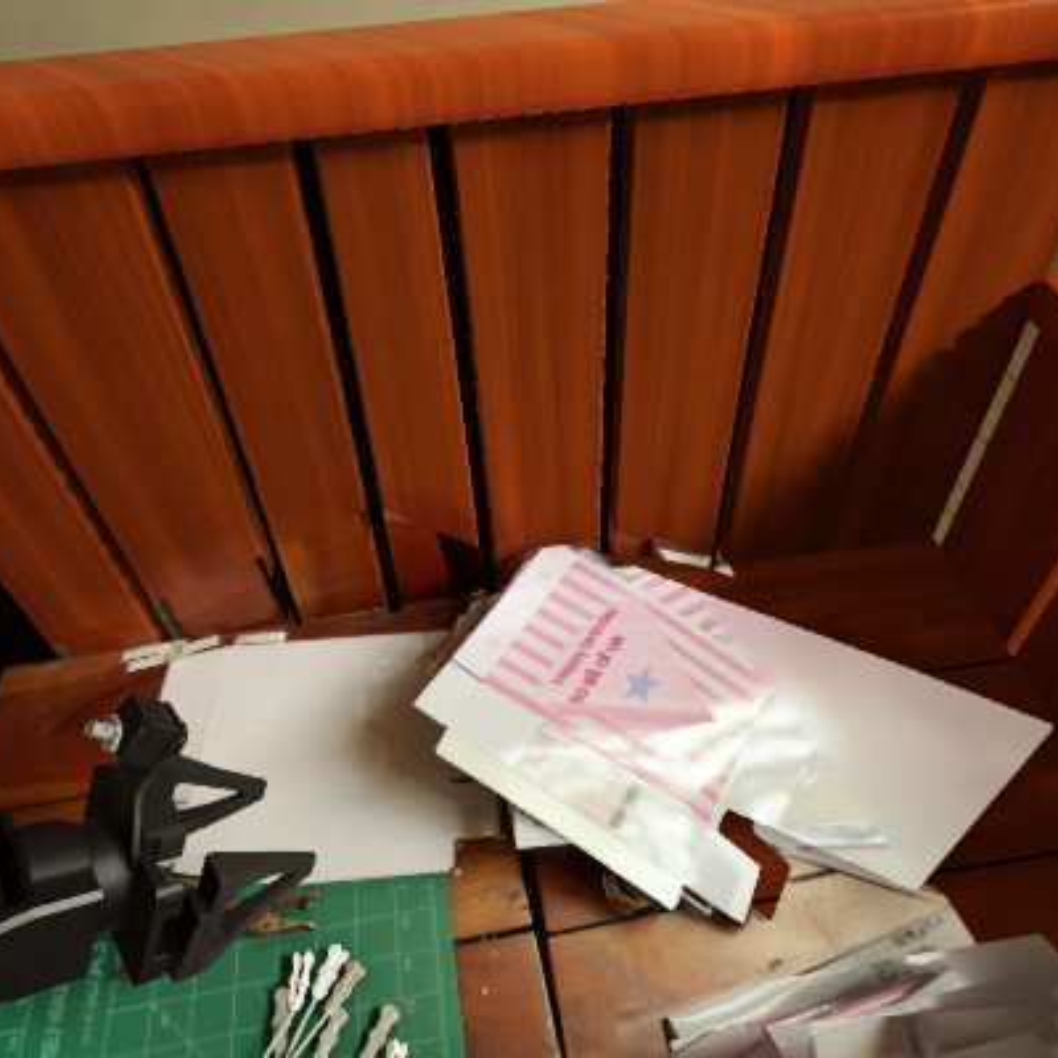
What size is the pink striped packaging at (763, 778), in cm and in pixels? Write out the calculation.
Physical size ≈ 35.9 cm
Opposite edges: (450, 661), (950, 848)
Size in the image = √((950 − 450)² + (848 − 661)²) = 534 px
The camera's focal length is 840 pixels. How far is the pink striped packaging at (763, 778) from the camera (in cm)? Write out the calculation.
Depth = focal length × physical size ÷ size in the image = 840 × 35.9 ÷ 534 = 56.5 cm
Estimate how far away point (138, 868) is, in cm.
42.2
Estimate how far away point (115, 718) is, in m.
0.411
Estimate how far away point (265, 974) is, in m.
0.530
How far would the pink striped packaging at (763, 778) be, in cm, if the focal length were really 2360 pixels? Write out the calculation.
Depth = focal length × physical size ÷ size in the image = 2360 × 35.9 ÷ 534 = 158.7 cm
